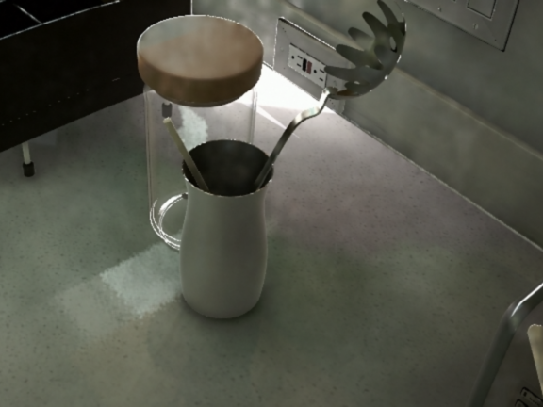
Operator: Say the depth of the wooden stick at (186, 154).
Robot: It's 71.5cm away.
Operator: what depth is the spot at pixel (47, 71) at
Robot: About 85.6cm from the camera.
Operator: Please tell me the depth of the spot at pixel (191, 177) as seen from the camera.
Robot: That's 74.7cm.
